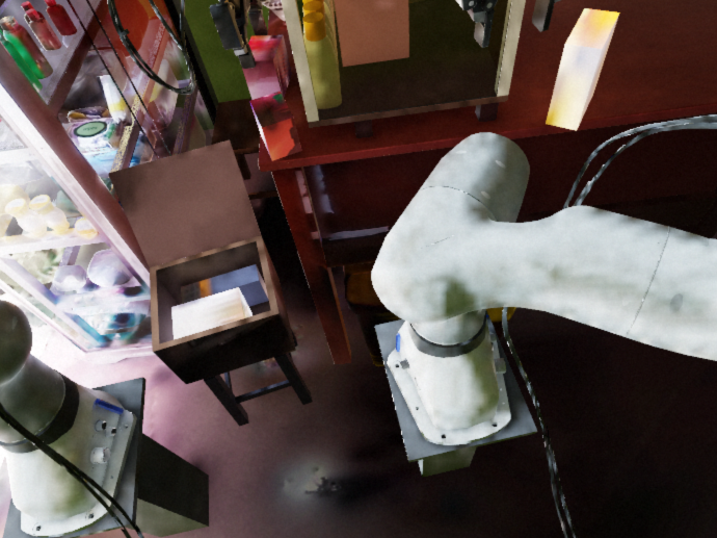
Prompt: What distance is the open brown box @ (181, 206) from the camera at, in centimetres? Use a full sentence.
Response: The camera is separated from the open brown box @ (181, 206) by 95.1 centimeters.

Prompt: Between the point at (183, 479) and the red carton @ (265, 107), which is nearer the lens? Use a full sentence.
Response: Of the red carton @ (265, 107) and the point at (183, 479), the camera is closer to the red carton @ (265, 107).

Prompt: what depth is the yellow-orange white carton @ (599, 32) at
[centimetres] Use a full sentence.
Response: Seen from the camera, the yellow-orange white carton @ (599, 32) lies at a depth of 59.2 centimeters.

